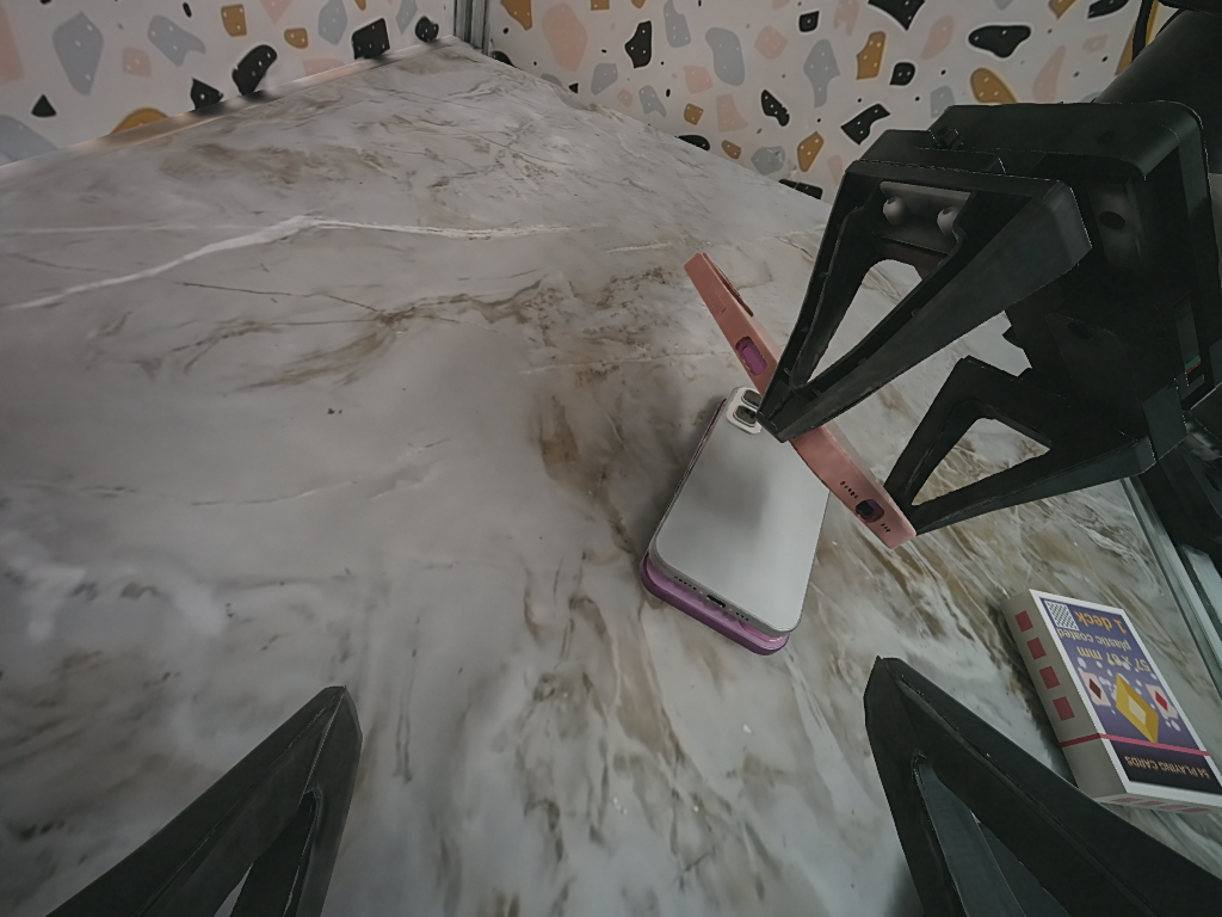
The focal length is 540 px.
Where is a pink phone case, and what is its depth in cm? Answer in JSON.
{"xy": [835, 460], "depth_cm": 15.2}
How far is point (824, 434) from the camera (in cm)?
15.2
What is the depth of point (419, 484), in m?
0.239
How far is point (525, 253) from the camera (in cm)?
37.7
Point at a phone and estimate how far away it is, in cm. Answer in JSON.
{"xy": [741, 511], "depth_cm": 25.9}
